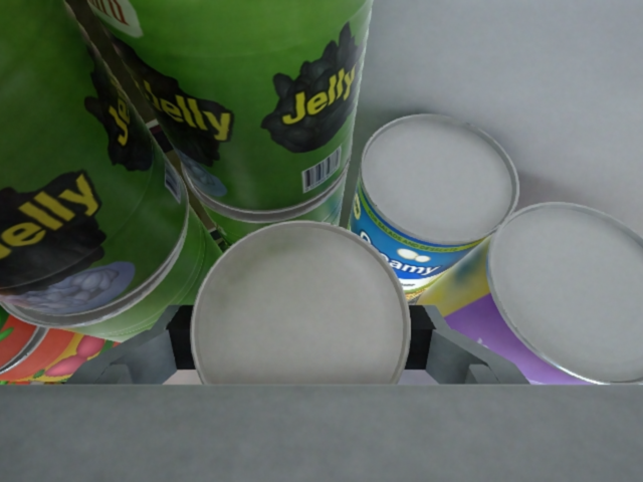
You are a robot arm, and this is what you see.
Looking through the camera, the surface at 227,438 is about 6 centimetres away.
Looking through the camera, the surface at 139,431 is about 6 centimetres away.
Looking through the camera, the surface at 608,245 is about 14 centimetres away.
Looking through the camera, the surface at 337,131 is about 12 centimetres away.
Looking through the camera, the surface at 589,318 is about 12 centimetres away.
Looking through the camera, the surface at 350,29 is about 9 centimetres away.
